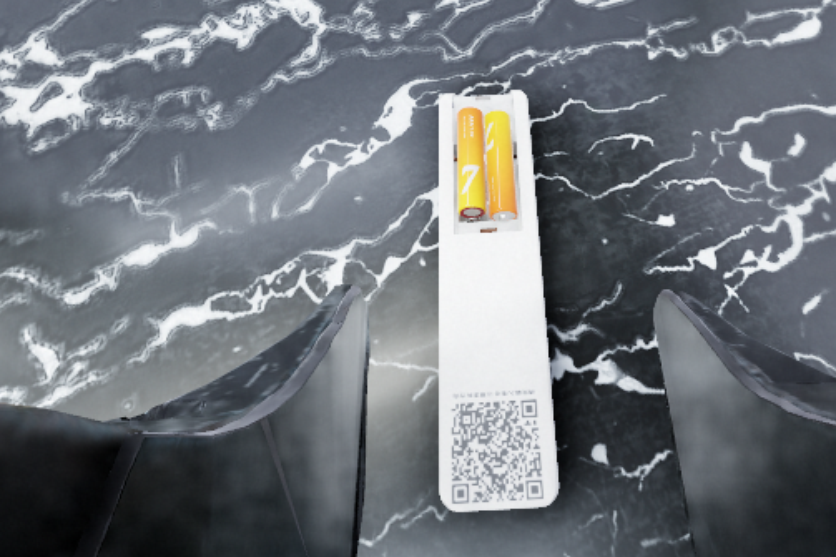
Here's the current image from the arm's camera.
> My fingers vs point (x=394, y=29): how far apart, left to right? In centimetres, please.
Close to 5.6 cm left.
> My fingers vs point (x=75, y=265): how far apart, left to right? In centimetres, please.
Close to 16.8 cm left.
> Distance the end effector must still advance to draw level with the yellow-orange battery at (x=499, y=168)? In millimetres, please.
About 69 mm.
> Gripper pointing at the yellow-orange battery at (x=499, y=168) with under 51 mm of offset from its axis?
Yes
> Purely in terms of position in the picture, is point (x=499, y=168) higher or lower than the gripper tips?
In the picture, point (x=499, y=168) appears higher than the gripper tips.
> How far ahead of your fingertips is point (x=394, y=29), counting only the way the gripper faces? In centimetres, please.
16.5 cm ahead.
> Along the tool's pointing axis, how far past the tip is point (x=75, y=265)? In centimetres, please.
5.0 cm forward.
